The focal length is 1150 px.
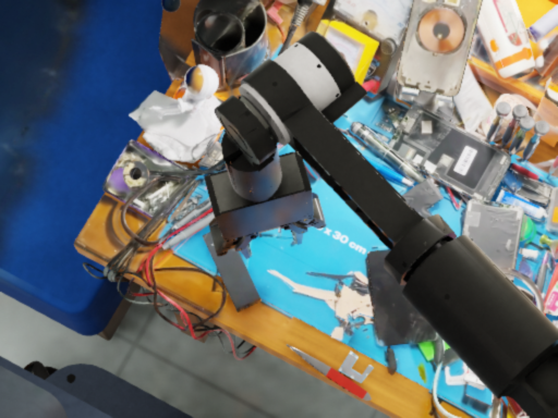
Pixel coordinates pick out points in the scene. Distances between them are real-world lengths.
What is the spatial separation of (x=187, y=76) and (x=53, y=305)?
442 mm

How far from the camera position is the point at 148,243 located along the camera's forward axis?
1.310m

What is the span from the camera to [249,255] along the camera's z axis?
1.244 m

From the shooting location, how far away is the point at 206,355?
74.26 inches

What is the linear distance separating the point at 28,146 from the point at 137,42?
222 millimetres

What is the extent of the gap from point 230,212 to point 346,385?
12.52 inches

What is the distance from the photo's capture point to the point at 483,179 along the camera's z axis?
1327 millimetres

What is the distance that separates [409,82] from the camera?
1298 mm

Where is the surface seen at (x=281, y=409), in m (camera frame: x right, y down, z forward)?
(0.004, 0.326, 1.857)

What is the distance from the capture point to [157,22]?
170.0 centimetres

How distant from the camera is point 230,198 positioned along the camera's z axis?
1.049 metres

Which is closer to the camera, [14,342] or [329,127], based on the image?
[329,127]

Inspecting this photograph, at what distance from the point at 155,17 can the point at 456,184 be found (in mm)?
594

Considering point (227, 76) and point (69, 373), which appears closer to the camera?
point (227, 76)

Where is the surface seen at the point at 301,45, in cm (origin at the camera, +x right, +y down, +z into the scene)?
(1.8, -13.0, 90.9)

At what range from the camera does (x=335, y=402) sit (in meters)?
1.861

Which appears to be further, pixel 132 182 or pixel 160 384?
pixel 160 384
